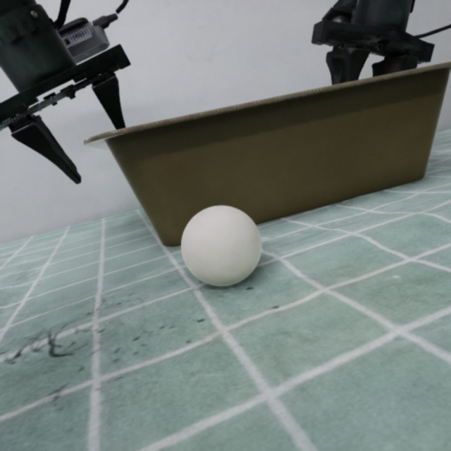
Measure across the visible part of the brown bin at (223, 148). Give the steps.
Actual size: about 25.0 cm
Edge pixels: (132, 190), (436, 127)
Apparent size = sqrt((436 - 132)^2 + (190 - 127)^2) = 310 px
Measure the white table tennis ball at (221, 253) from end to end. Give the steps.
Actual size: about 3.8 cm
Edge pixels: (221, 205), (221, 285)
Apparent size = 285 - 205 = 80 px
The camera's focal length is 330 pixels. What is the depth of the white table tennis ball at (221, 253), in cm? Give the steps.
Distance = focal length * actual size / apparent size = 330 * 3.8 / 80 = 15.7 cm
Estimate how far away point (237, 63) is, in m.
0.510
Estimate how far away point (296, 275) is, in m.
0.161
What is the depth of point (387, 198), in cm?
26.2
